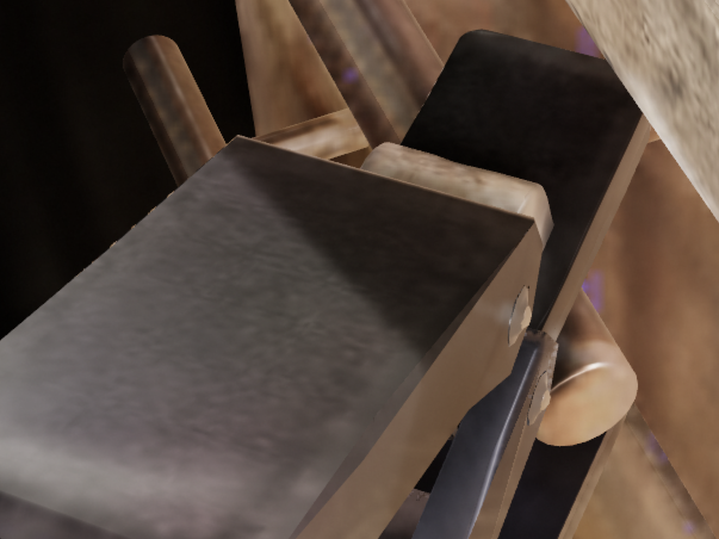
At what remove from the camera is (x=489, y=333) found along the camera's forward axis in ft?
0.534

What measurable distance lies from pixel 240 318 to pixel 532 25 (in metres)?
0.155

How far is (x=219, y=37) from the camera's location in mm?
522

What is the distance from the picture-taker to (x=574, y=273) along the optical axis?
20.0cm

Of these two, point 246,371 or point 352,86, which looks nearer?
point 246,371

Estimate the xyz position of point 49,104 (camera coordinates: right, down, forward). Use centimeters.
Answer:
(-7.4, -4.0, 51.7)

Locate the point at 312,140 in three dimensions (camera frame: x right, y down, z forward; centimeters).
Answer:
(-0.9, -2.5, 41.3)

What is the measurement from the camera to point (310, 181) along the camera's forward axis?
0.169 metres

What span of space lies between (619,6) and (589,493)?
0.107 m

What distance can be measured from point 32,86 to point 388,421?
38.1 cm

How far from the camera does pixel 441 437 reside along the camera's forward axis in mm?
157

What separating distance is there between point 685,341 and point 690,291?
0.011 meters

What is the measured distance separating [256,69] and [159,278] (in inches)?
14.28

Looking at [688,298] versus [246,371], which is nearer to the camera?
[246,371]

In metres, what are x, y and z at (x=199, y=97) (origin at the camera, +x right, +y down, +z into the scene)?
(-0.032, -0.034, 0.423)

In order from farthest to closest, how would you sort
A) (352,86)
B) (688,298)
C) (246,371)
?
(688,298), (352,86), (246,371)

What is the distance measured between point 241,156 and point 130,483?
1.79 inches

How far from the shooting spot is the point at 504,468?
0.596 feet

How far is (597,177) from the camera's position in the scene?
0.205 metres

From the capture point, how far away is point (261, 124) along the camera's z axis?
531 mm

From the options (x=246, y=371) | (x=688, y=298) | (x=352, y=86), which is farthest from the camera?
(x=688, y=298)

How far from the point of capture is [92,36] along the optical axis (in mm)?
507
